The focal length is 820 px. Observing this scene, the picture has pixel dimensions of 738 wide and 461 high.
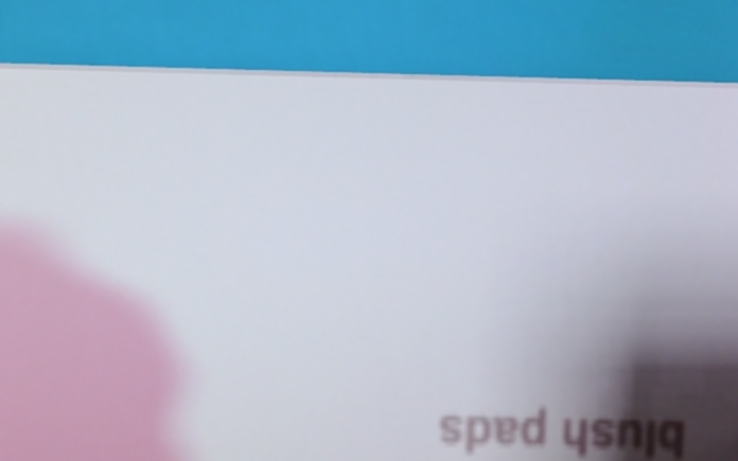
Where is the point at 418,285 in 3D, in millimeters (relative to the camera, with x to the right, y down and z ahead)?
(4, 5, 73)

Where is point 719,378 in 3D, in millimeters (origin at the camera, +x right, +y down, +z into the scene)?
(31, 13, 75)

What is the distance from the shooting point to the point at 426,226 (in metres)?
0.073

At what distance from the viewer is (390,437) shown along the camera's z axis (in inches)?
2.86

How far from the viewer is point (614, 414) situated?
7.4 centimetres

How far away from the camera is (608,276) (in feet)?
0.243

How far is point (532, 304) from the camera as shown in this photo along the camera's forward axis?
73mm

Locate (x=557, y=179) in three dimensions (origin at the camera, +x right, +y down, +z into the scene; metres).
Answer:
(0.016, -0.004, 0.074)

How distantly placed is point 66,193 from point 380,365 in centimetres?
3.1

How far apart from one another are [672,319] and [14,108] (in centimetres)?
6.1

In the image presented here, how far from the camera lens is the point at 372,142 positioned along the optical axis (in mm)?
73

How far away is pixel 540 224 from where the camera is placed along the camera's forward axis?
74mm

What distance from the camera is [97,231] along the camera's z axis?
71 mm

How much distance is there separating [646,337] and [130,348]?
46 millimetres

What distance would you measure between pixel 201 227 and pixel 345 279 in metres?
0.013

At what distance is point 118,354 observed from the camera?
0.071 metres

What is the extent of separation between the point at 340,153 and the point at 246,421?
25 mm

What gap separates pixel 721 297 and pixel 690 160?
12 millimetres
